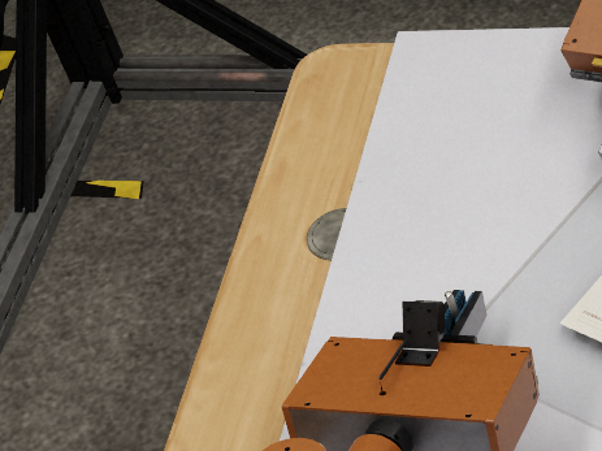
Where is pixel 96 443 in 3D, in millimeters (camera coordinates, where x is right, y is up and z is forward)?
(-277, -297, 2139)

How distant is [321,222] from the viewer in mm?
1355

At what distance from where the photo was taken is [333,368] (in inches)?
43.73

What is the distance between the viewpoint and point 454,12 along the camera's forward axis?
259.6 centimetres

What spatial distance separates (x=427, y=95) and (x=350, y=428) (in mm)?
440

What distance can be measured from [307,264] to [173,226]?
1.091 m

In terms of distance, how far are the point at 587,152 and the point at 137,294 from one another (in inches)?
44.36

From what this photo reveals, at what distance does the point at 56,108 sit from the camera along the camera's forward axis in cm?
267.0

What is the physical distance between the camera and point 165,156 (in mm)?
2517

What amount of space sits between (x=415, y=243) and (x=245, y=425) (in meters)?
0.209

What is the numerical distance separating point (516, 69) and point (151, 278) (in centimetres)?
103.8

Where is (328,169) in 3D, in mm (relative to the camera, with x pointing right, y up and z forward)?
(25, 50, 1403)

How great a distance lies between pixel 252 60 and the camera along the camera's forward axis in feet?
8.349

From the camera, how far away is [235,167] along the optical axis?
246.0 centimetres

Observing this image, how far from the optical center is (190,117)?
8.431 ft

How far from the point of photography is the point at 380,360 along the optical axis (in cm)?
110.6

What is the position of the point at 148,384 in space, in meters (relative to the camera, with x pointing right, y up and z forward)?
(-0.212, -0.222, 2.191)

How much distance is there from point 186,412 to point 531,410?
30.3cm
